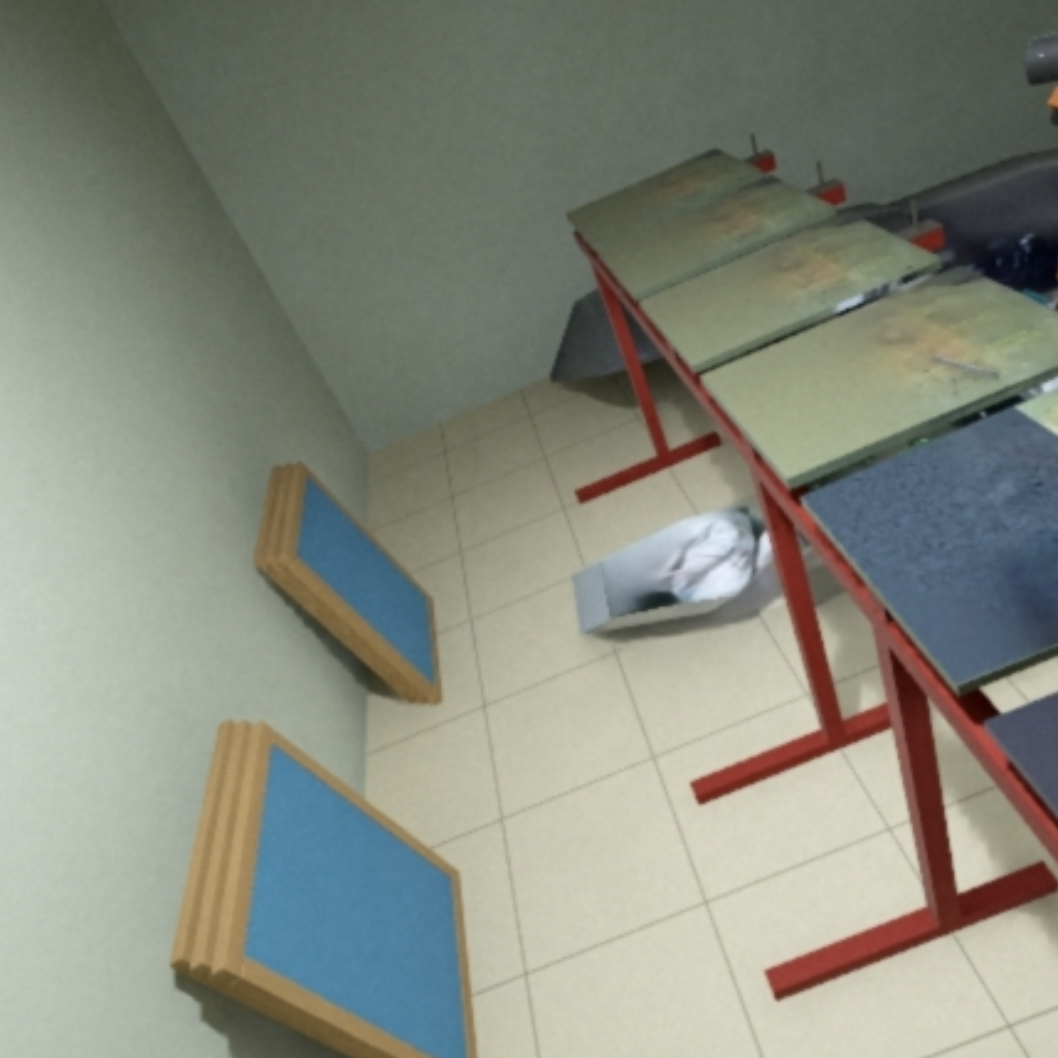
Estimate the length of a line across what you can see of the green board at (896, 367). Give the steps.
Physical span ≈ 51.8 cm
Edge pixels: (742, 433), (1045, 305)
Apparent span = √((1045 - 742)² + (433 - 305)²) = 329 px
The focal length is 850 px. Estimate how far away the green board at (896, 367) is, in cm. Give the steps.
Distance = focal length × physical span / apparent span = 850 × 51.8 / 329 = 133.8 cm
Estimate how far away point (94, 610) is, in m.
1.472
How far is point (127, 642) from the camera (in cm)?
152.4
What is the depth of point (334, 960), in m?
1.433
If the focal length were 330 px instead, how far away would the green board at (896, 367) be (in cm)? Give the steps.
Distance = focal length × physical span / apparent span = 330 × 51.8 / 329 = 52.0 cm
